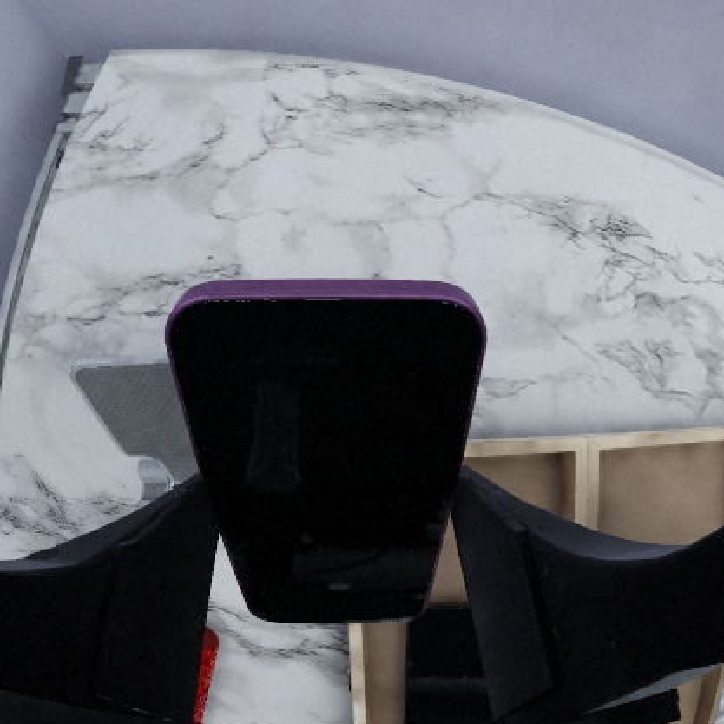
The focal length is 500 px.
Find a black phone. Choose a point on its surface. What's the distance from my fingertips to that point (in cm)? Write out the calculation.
Where the fingertips would meet: pixel (328, 462), depth ≈ 14.2 cm
Black phone: pixel (301, 464), depth ≈ 12.8 cm
Ahead = object depth − fingertip depth = 12.8 − 14.2 = -1.4 cm
Right of the fingertips ≈ -0.5 cm
Down from the fingertips ≈ -0.1 cm
Distance = √(ahead² + right² + down²) = √((-1.4)² + (-0.5)² + (-0.1)²) = 1.5 cm
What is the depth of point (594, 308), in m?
0.313
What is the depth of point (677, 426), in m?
0.318
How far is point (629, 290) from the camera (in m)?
0.316
